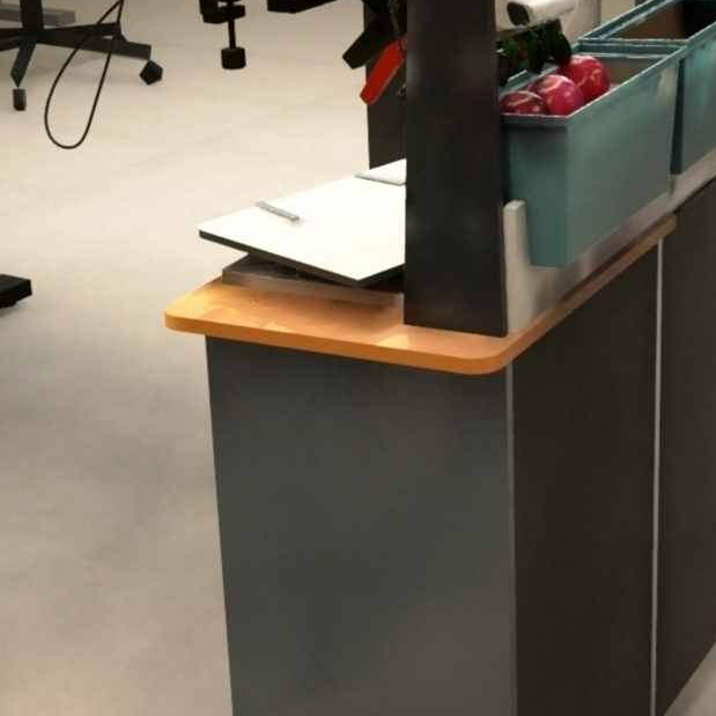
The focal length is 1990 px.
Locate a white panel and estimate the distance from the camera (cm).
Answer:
(331, 231), 163.4 cm

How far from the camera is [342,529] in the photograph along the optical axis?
1637mm

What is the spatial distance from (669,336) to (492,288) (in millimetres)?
408

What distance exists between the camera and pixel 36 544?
2519mm

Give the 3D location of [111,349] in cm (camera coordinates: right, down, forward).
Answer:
(-39.3, -1.3, 316.5)

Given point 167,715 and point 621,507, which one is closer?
point 621,507

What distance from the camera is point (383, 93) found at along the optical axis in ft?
7.94

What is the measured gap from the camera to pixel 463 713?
164.2cm

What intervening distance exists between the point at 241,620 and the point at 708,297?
0.57 meters

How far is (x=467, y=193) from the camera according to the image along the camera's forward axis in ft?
4.84

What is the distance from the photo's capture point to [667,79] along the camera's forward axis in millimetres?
1635

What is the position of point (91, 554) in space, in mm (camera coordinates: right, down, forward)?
(-333, 246, 2485)

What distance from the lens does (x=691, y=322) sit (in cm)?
190.6

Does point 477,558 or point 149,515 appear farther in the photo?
point 149,515

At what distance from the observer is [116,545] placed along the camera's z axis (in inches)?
98.68

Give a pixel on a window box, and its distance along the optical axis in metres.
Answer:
(558,161), 1.465 metres

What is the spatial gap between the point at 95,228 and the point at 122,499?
1244mm

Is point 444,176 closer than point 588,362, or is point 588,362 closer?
point 444,176

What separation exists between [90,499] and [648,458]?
1014mm

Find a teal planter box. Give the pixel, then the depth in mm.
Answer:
(685, 13), 1910 mm
